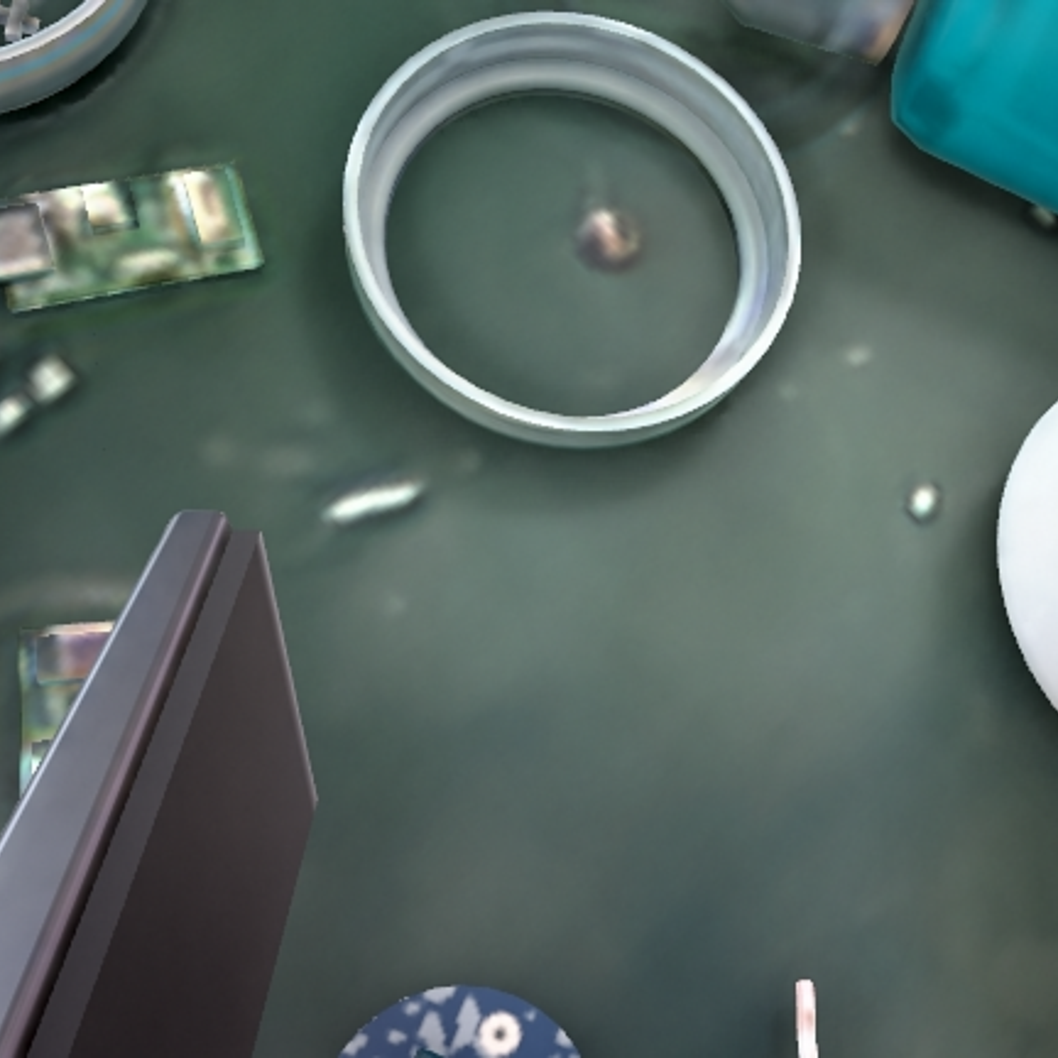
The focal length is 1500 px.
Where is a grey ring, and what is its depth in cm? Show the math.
Pixel: (760, 172)
Endpoints: (345, 231), (800, 231)
Size in pixels = 800 - 345 = 455 px
Real size ≈ 5.9 cm
Distance from the camera = focal length * real size / size in pixels = 1500 * 5.9 / 455 = 19.5 cm
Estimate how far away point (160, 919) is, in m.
0.086
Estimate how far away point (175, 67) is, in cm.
19.8
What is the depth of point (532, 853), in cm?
18.0
